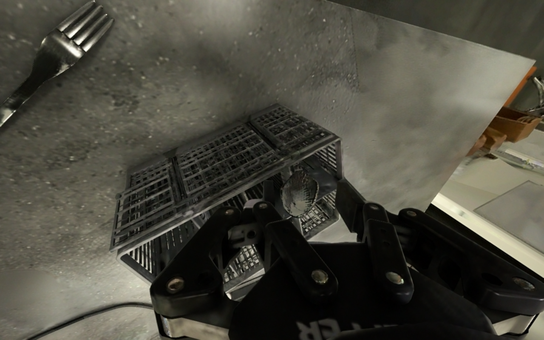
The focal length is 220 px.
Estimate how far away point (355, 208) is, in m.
0.136
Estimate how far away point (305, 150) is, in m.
0.205
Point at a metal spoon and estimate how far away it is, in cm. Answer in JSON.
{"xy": [296, 191], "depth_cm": 19.4}
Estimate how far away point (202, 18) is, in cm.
20.4
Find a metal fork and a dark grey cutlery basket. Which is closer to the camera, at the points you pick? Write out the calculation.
Metal fork: at (48, 55), depth ≈ 15.8 cm
Dark grey cutlery basket: at (200, 201), depth ≈ 17.9 cm
Compare the depths: 15.8 < 17.9
Answer: metal fork
